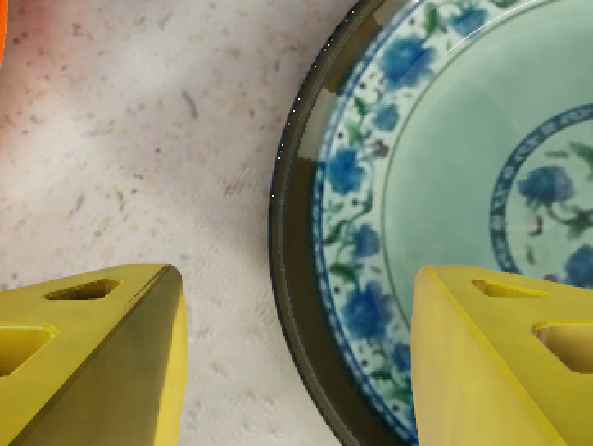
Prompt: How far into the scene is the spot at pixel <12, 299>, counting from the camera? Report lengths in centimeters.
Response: 6.0 cm

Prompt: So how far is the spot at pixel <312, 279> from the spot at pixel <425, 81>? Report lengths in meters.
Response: 0.054 m

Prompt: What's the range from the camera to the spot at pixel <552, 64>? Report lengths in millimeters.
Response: 161 mm

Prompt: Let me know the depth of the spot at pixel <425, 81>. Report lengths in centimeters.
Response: 16.8 cm

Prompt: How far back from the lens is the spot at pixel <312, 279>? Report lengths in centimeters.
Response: 16.7 cm

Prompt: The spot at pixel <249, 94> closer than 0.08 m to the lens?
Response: no

